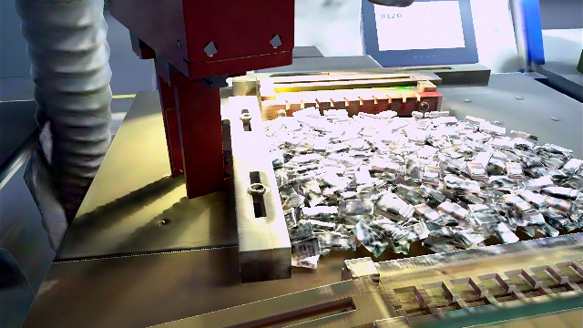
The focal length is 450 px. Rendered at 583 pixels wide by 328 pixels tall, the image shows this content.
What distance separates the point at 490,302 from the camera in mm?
165

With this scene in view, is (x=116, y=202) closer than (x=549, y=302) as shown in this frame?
No

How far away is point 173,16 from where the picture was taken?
6.39 inches

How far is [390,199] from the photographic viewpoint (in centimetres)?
21.7

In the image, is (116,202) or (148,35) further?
(116,202)

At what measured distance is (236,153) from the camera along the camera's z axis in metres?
0.27

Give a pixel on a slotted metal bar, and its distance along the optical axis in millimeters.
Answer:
(264,260), 191 millimeters

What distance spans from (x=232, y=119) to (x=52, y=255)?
134.5cm

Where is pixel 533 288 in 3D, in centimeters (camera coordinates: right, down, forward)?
(9.5, 4.9, 17.6)

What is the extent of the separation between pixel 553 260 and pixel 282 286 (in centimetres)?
11.4

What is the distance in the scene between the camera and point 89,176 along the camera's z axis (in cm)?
54.0

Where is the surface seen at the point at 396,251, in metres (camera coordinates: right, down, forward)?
(0.050, 0.041, 0.211)

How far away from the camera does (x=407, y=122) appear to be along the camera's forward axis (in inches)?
12.46

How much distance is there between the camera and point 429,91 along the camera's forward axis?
36.7 cm

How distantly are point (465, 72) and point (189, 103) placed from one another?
0.971 ft

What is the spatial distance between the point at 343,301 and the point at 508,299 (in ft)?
0.21

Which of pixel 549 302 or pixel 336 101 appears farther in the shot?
pixel 336 101

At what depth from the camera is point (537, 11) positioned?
2.467ft
